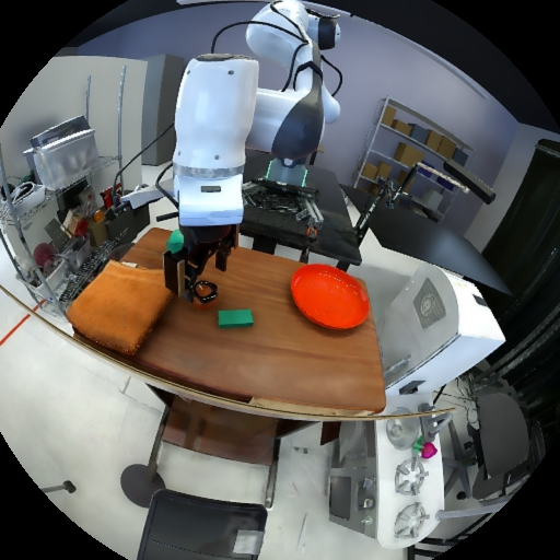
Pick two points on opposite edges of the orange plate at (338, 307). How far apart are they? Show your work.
Physical size ≈ 18.4 cm
Edge pixels: (294, 273), (364, 320)
Size in the image = √((364 − 294)² + (320 − 273)²) = 84 px
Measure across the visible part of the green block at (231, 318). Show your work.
Physical size ≈ 5.9 cm
Edge pixels: (218, 319), (252, 317)
Size in the image = √((252 − 218)² + (319 − 317)²) = 34 px
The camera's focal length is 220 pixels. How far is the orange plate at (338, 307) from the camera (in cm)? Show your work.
Depth = focal length × physical size ÷ size in the image = 220 × 18.4 ÷ 84 = 48.2 cm
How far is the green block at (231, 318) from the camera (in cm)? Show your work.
Depth = focal length × physical size ÷ size in the image = 220 × 5.9 ÷ 34 = 38.2 cm
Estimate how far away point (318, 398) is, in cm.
30.8
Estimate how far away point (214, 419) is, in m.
0.785
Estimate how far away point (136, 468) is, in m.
0.538
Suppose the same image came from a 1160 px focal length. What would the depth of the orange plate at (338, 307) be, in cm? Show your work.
Depth = focal length × physical size ÷ size in the image = 1160 × 18.4 ÷ 84 = 254.1 cm
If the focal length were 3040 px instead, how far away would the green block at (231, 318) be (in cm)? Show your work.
Depth = focal length × physical size ÷ size in the image = 3040 × 5.9 ÷ 34 = 527.5 cm
